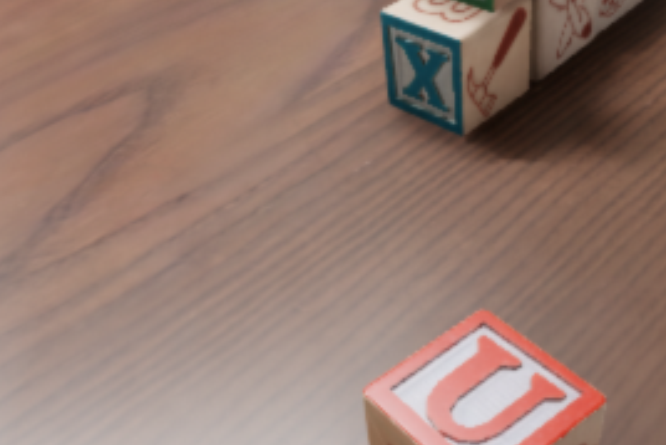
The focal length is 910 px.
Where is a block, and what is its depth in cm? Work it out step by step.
Location: (456, 78)
Edge pixels: (385, 61), (529, 65)
Apparent size = √((529 − 385)² + (65 − 61)²) = 144 px
True size ≈ 4.1 cm
Distance from the camera = focal length × true size ÷ apparent size = 910 × 4.1 ÷ 144 = 25.9 cm
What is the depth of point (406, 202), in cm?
23.6
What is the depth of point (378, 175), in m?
0.245
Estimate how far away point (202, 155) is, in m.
0.260
